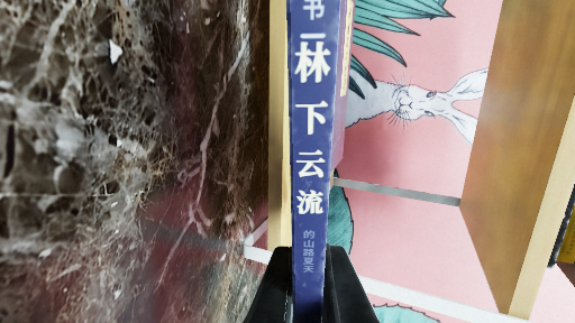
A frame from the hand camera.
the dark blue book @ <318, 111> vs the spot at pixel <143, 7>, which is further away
The spot at pixel <143, 7>
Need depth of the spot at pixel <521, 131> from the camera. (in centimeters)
21.0 cm
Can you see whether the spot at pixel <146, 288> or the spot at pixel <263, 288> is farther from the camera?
The spot at pixel <146, 288>
